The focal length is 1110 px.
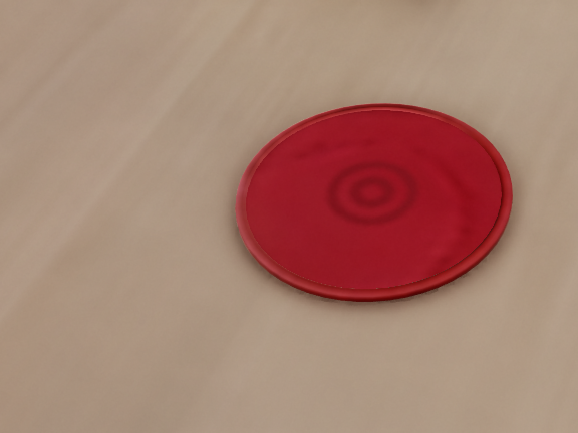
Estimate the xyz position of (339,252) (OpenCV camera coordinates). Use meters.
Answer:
(0.016, 0.011, 0.346)

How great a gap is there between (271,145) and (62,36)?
120 millimetres

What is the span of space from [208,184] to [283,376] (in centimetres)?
8.8

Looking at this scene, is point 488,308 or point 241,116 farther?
point 241,116

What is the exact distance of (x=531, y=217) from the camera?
1.152ft

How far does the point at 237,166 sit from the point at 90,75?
84mm

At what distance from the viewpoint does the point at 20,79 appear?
1.429ft

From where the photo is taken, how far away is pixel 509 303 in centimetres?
32.7

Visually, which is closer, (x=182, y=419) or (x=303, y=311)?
(x=182, y=419)

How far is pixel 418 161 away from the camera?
1.216 ft

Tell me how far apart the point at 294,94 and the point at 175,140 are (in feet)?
0.16

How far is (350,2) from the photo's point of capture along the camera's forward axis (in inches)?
17.60

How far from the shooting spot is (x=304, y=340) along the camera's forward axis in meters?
0.33

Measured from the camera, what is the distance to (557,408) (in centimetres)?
29.9

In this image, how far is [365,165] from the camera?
372mm

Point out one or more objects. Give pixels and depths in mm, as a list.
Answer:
- red round coaster (404, 181): 365 mm

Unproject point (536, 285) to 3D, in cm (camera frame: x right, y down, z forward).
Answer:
(7.4, 2.1, 33.1)
